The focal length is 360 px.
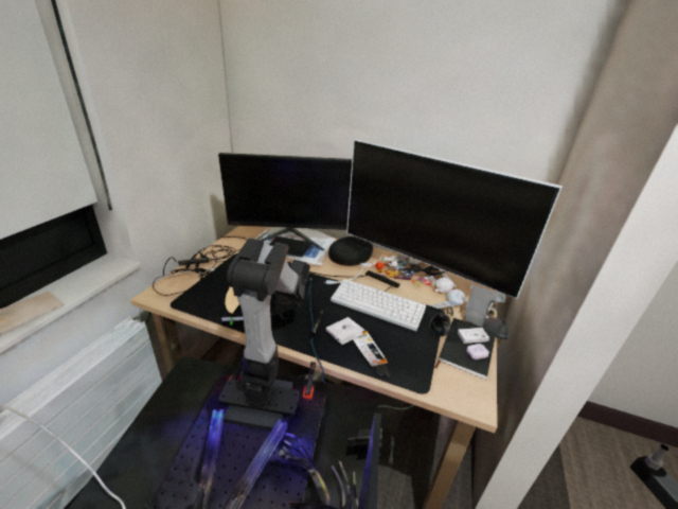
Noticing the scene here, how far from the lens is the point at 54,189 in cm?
117.2

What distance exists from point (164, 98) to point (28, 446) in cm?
122.5

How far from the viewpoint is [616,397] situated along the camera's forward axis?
1735 mm

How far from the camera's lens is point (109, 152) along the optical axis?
47.31 inches

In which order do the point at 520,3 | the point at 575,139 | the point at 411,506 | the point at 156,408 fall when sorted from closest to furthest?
the point at 156,408, the point at 520,3, the point at 575,139, the point at 411,506

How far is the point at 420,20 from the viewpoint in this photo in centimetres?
130.1

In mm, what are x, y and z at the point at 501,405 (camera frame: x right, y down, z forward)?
(631, 585, 1384)

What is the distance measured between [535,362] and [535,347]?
0.055 metres

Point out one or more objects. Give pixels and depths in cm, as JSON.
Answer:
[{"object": "desk mat", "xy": [296, 332], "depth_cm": 115.8}, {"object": "small white box", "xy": [466, 337], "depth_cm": 115.1}, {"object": "monitor", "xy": [423, 210], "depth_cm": 129.6}, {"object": "white keyboard", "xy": [386, 305], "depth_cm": 125.6}]

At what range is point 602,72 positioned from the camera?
3.843ft

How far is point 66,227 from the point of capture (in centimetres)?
129.1

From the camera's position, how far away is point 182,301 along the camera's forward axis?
49.27 inches

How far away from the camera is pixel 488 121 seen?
1.375 meters

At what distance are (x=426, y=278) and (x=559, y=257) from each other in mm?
490

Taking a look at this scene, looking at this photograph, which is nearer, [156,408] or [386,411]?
[156,408]

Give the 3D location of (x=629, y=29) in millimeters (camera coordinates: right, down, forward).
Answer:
(833, -645, 1022)

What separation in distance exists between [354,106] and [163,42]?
75.2 centimetres
